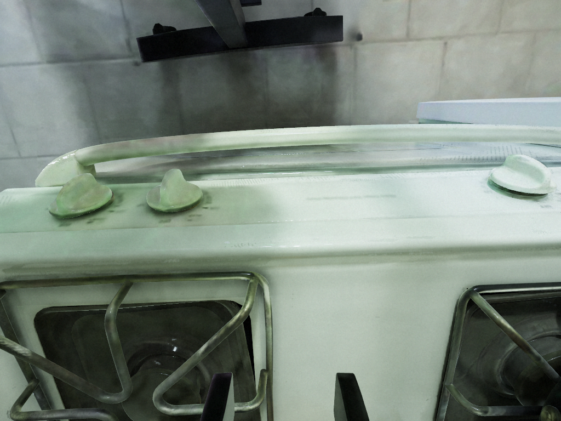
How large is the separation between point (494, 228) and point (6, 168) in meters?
1.492

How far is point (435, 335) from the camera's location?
0.275m

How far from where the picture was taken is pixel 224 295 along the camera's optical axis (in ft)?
0.839

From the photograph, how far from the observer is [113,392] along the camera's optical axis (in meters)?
0.316

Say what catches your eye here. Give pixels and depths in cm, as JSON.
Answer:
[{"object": "grate", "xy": [28, 357], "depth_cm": 21.5}, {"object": "burner knob", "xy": [534, 180], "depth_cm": 27.1}]

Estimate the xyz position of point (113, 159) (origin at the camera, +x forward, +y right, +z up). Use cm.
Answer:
(34.3, -19.3, 5.9)

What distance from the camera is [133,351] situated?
0.296 meters

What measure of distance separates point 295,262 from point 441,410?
0.729 feet

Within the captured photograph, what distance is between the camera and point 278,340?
0.273 meters

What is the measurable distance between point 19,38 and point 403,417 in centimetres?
142.1

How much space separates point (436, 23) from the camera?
986 mm

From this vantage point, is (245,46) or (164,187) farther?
(245,46)

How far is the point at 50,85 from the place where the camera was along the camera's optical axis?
1.020 metres

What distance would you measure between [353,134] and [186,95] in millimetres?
877

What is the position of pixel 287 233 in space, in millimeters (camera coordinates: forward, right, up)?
(243, 6, -19)

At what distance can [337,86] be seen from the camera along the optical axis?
3.422ft

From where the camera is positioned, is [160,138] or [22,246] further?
[160,138]

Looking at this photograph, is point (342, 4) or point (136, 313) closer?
point (136, 313)
